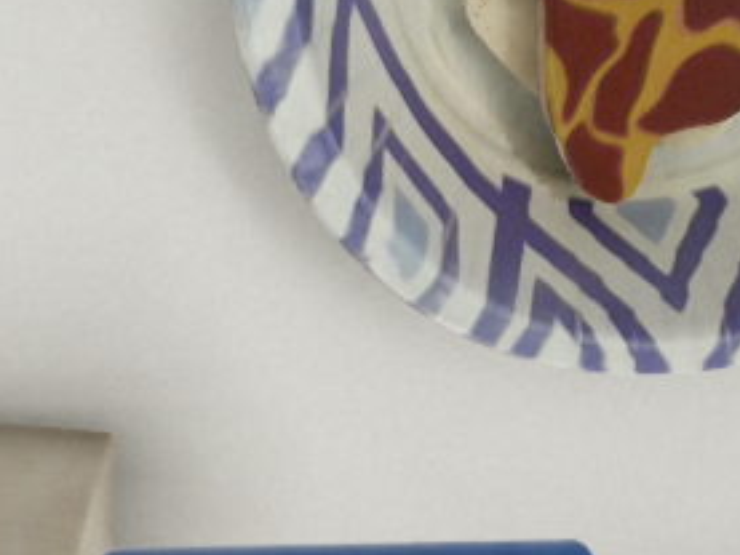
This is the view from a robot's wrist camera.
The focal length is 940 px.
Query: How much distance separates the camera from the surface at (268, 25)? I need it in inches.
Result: 6 inches
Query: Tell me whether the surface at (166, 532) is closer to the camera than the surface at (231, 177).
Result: no
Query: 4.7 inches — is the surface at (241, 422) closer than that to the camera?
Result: no
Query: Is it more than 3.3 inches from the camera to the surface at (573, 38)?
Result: yes
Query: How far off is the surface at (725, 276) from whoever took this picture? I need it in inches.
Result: 7 inches
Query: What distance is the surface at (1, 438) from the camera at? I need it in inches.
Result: 8 inches
